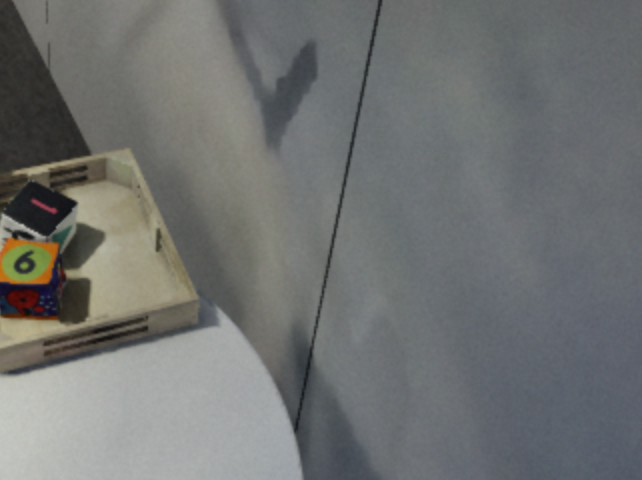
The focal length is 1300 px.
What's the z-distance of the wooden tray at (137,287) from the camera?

I'd say 177 centimeters.

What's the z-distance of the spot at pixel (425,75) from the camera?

I'd say 171 centimeters.

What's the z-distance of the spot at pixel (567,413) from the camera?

I'd say 160 centimeters.

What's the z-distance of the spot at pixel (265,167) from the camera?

I'd say 232 centimeters.

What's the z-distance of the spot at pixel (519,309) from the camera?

I'd say 164 centimeters.

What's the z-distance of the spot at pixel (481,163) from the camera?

I'd say 164 centimeters.

